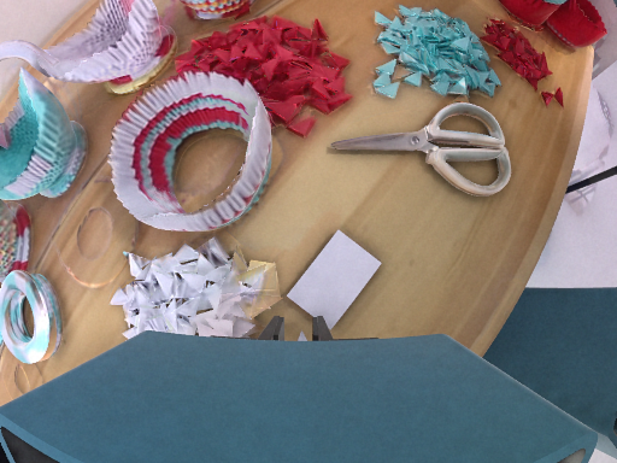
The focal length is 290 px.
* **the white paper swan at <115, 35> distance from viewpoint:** 0.23 m
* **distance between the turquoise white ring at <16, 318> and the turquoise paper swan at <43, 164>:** 0.18 m
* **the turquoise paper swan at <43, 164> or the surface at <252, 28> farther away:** the surface at <252, 28>
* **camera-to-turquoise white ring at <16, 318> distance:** 0.19 m
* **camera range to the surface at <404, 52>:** 0.24 m
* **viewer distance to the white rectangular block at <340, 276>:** 0.21 m
